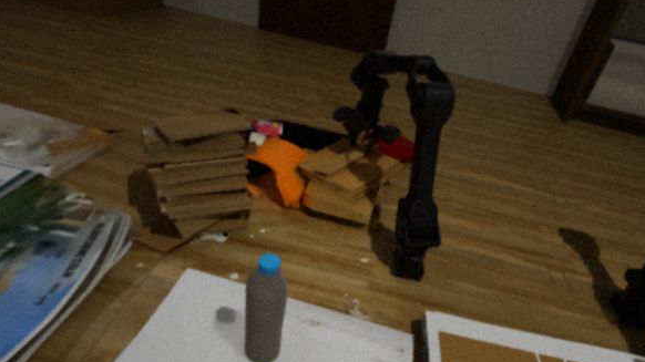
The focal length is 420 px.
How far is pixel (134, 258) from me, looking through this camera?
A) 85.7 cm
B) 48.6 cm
A
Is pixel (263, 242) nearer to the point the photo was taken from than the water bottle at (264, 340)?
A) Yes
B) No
B
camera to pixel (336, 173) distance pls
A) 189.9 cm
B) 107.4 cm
B
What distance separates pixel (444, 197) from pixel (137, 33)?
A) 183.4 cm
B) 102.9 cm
A
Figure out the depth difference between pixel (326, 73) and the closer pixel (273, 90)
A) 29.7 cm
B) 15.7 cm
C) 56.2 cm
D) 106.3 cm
A
